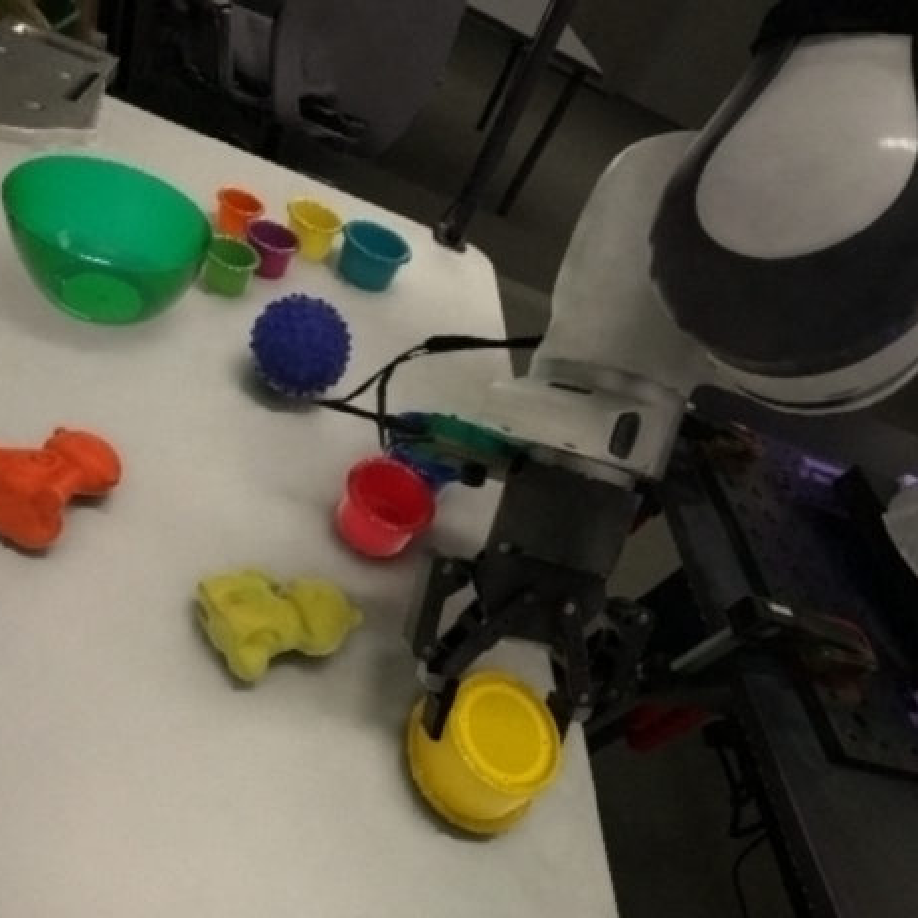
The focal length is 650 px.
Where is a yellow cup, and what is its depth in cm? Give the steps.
Location: (497, 713)
Edges: (417, 783), (555, 723)
Apparent size = sqrt((555 - 417)^2 + (783 - 723)^2) = 150 px
Physical size: about 8.8 cm
Depth = focal length * physical size / apparent size = 650 * 8.8 / 150 = 38.1 cm
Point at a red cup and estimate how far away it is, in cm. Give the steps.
Location: (382, 483)
Edges: (347, 539), (415, 472)
Apparent size = sqrt((415 - 347)^2 + (539 - 472)^2) = 95 px
Physical size: about 7.3 cm
Depth = focal length * physical size / apparent size = 650 * 7.3 / 95 = 49.9 cm
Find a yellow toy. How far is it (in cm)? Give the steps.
Location: (232, 602)
Edges: (210, 636), (340, 590)
Apparent size = sqrt((340 - 210)^2 + (636 - 590)^2) = 138 px
Physical size: about 8.3 cm
Depth = focal length * physical size / apparent size = 650 * 8.3 / 138 = 39.1 cm
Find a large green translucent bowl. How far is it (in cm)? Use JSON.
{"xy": [131, 242], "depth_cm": 57.7}
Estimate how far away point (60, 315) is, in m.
0.523
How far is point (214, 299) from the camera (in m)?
0.613
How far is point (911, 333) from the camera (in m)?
0.239
